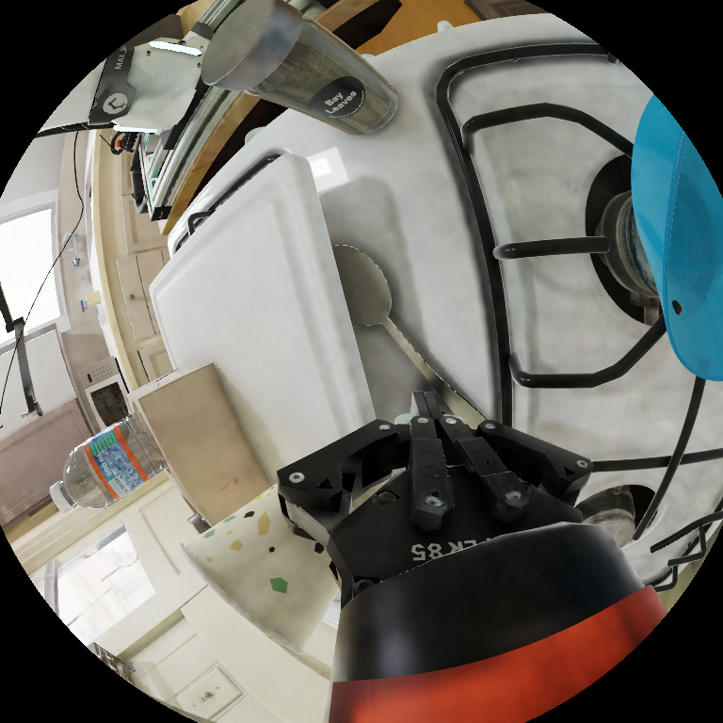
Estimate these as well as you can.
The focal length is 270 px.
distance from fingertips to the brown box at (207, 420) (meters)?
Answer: 0.18 meters
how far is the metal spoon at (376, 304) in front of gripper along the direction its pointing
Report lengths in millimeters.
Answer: 6 millimeters
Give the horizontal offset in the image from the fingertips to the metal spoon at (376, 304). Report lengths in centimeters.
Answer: left: 3 centimeters
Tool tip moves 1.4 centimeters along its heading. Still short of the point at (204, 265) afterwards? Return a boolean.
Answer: true
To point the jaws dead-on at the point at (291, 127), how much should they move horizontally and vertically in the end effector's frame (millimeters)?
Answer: left: 88 millimeters, up: 193 millimeters
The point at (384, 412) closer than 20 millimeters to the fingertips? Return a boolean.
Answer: false
